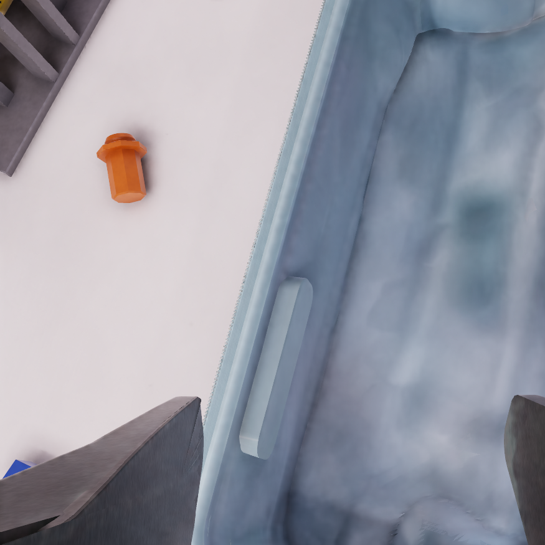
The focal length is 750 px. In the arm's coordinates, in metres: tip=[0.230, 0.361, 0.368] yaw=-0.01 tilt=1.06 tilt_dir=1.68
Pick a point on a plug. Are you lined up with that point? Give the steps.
Plug: pixel (123, 146)
Where the gripper would land if lowered vertically: (450, 488)
Offset right in the image ≈ -0.211 m
Offset up in the image ≈ 0.230 m
Image right, in the arm's axes = (cos(yaw), sin(yaw)) = (cos(-0.01), sin(-0.01)) = (1.000, -0.010)
Image up, in the arm's axes = (-sin(yaw), cos(yaw)) = (0.010, 1.000)
Move = offset right · image right + offset up · image up = -0.211 · (1.000, -0.010) + 0.230 · (0.010, 1.000) = (-0.209, 0.232) m
Target = tip + move = (0.230, 0.361) + (-0.209, 0.232) = (0.021, 0.593) m
Length of the move = √((-0.209)² + 0.232²) = 0.312 m
Lined up (within 0.02 m)? 0.312 ≥ 0.02, so no
